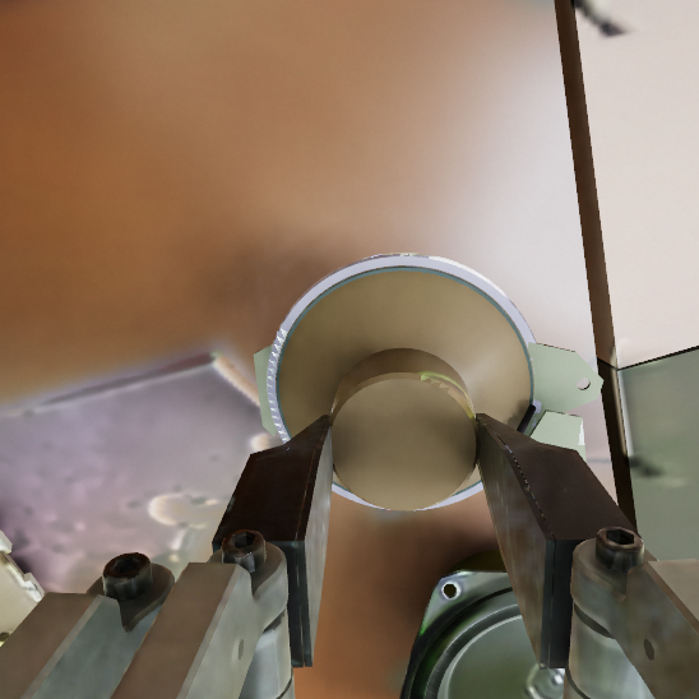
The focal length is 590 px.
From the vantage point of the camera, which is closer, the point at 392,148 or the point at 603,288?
the point at 392,148

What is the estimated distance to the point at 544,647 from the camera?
0.083 meters

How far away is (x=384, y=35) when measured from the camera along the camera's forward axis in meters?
0.177

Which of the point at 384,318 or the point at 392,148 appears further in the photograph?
the point at 392,148

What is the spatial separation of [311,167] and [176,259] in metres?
0.052

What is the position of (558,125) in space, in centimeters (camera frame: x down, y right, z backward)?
(-7.3, 6.8, -18.8)

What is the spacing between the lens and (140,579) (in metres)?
0.068

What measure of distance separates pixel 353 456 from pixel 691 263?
0.150m

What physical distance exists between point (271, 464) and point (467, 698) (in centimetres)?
14.1

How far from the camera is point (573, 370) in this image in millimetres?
147

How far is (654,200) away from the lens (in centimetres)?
19.7

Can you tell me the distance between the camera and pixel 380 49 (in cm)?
17.8

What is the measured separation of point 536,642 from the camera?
85mm

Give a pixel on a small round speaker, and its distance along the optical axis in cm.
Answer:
[401,342], 13.7 cm

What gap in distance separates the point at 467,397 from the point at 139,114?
131 mm

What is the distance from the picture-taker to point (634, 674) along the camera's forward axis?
69 mm

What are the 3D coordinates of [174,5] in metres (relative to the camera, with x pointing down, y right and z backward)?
(-0.102, -0.052, -0.171)

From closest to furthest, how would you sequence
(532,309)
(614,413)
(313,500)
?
(313,500), (532,309), (614,413)
